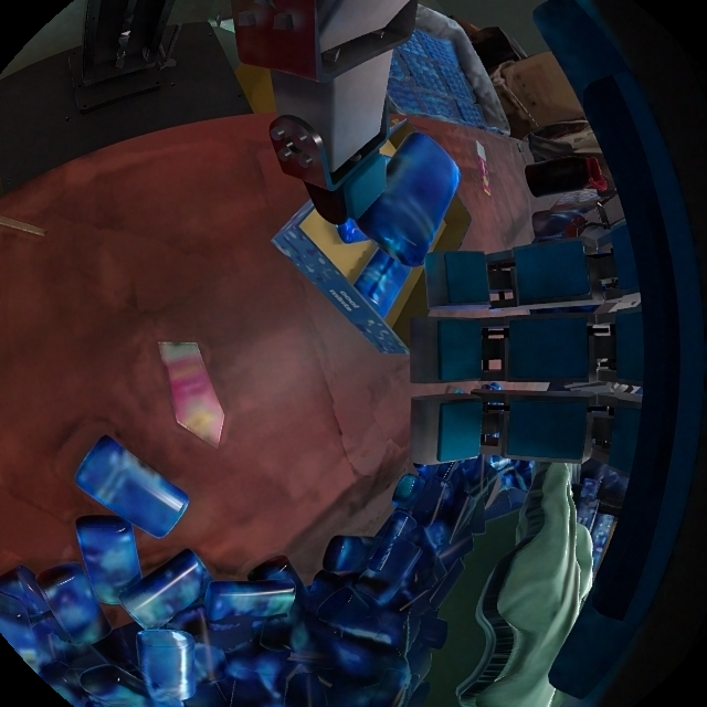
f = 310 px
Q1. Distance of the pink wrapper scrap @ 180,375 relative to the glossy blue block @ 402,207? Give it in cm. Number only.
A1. 14.3

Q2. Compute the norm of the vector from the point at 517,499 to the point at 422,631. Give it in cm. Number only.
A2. 21.7

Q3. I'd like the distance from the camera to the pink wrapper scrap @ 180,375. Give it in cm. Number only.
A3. 15.7

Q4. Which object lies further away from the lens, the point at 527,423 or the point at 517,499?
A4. point at 517,499

